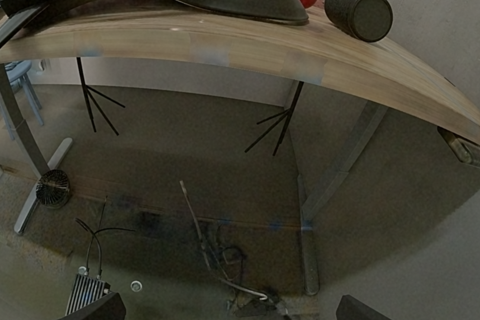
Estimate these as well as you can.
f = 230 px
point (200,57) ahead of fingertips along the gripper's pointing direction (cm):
9.8
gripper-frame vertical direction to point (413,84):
up
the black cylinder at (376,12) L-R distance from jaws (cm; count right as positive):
+20.1
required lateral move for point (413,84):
right
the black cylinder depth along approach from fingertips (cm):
21.0
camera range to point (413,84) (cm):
16.7
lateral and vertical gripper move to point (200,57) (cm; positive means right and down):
-2.2, -11.8
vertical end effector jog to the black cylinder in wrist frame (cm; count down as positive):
-22.9
